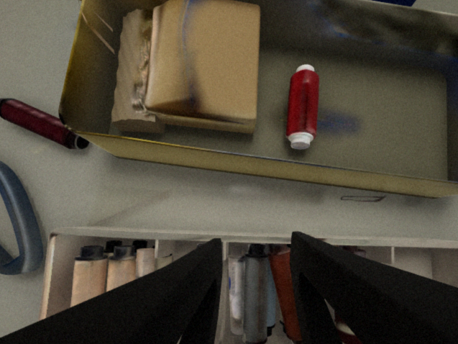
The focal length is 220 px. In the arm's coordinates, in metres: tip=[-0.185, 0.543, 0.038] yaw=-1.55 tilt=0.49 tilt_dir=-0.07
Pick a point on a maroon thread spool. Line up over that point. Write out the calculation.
Maroon thread spool: at (30, 114)
Spot straight below the gripper: (250, 240)
Error right in the image ≈ -0.145 m
Error up in the image ≈ 0.081 m
Image right, in the arm's axes = (cos(yaw), sin(yaw)) = (cos(-1.55), sin(-1.55)) = (0.021, -1.000)
Image up, in the arm's axes = (-sin(yaw), cos(yaw)) = (1.000, 0.021)
Move = error right · image right + error up · image up = -0.145 · (0.021, -1.000) + 0.081 · (1.000, 0.021) = (0.078, 0.147) m
Target = tip + move = (-0.185, 0.543) + (0.078, 0.147) = (-0.107, 0.690) m
Length of the move = √(0.078² + 0.147²) = 0.166 m
Lined up before moving (within 0.02 m)? 0.166 ≥ 0.02, so no
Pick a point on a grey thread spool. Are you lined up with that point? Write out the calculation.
Grey thread spool: at (259, 315)
Spot straight below the gripper: (250, 240)
Error right in the image ≈ 0.005 m
Error up in the image ≈ -0.042 m
Image right, in the arm's axes = (cos(yaw), sin(yaw)) = (cos(-1.55), sin(-1.55)) = (0.021, -1.000)
Image up, in the arm's axes = (-sin(yaw), cos(yaw)) = (1.000, 0.021)
Move = error right · image right + error up · image up = 0.005 · (0.021, -1.000) + (-0.042) · (1.000, 0.021) = (-0.042, -0.006) m
Target = tip + move = (-0.185, 0.543) + (-0.042, -0.006) = (-0.227, 0.537) m
Length of the move = √((-0.042)² + (-0.006)²) = 0.042 m
Lined up (within 0.02 m)? 0.042 ≥ 0.02, so no
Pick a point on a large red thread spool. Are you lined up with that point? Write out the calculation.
Large red thread spool: at (308, 80)
Spot straight below the gripper: (250, 240)
Error right in the image ≈ 0.040 m
Error up in the image ≈ 0.107 m
Image right, in the arm's axes = (cos(yaw), sin(yaw)) = (cos(-1.55), sin(-1.55)) = (0.021, -1.000)
Image up, in the arm's axes = (-sin(yaw), cos(yaw)) = (1.000, 0.021)
Move = error right · image right + error up · image up = 0.040 · (0.021, -1.000) + 0.107 · (1.000, 0.021) = (0.108, -0.038) m
Target = tip + move = (-0.185, 0.543) + (0.108, -0.038) = (-0.077, 0.505) m
Length of the move = √(0.108² + (-0.038)²) = 0.114 m
Lined up (within 0.02 m)? 0.114 ≥ 0.02, so no
